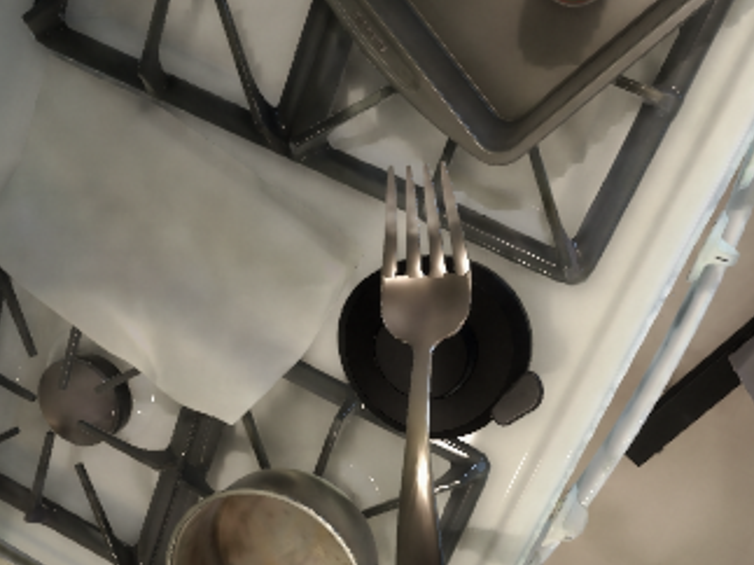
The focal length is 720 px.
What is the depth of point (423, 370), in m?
0.195
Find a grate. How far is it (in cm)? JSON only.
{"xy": [45, 26], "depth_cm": 53.8}
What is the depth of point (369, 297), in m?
0.491
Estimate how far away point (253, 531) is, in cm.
57.7
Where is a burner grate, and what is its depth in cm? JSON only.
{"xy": [692, 54], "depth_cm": 44.4}
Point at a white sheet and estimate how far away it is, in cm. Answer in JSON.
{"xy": [220, 325], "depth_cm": 54.9}
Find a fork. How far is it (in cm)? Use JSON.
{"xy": [409, 316], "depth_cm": 20.7}
